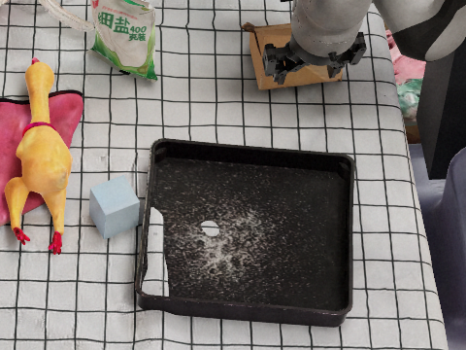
Question: will need to grip the black tray seen at (289, 257), how wide is it
Use a full sentence.
Answer: From the image, the width of the black tray seen at (289, 257) is estimated at 0.28 m.

Question: How far away does the orange rubber chicken seen at (43, 155) sit from the point where this was shot? Use a full sentence.
Answer: The distance from the camera to the orange rubber chicken seen at (43, 155) is 2.52 m.

Question: Estimate how far from the lens the light blue cube seen at (108, 204) is. Use a full sentence.
Answer: From where the picture was taken, the light blue cube seen at (108, 204) is about 2.50 m away.

